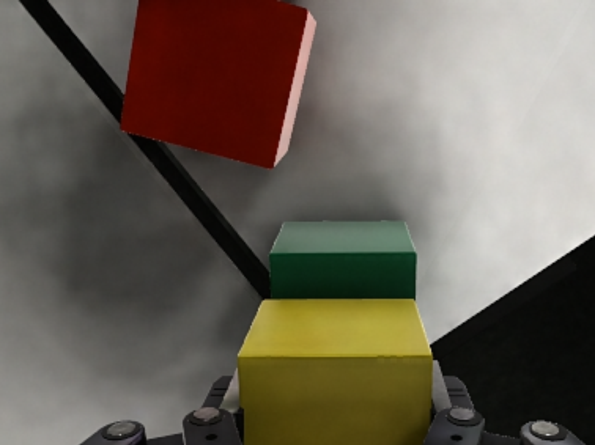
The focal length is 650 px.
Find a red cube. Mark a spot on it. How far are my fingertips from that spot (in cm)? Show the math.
Where the fingertips would meet: pixel (339, 386), depth ≈ 20.4 cm
Red cube: pixel (232, 110), depth ≈ 20.1 cm
Ahead = object depth - fingertip depth = 20.1 - 20.4 = -0.3 cm
Right of the fingertips ≈ -3.3 cm
Down from the fingertips ≈ -8.6 cm
Total distance = sqrt(ahead^2 + right^2 + down^2) = sqrt((-0.3)^2 + (-3.3)^2 + (-8.6)^2) = 9.2 cm
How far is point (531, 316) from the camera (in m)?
1.062
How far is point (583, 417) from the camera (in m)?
1.119
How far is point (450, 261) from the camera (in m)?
0.268
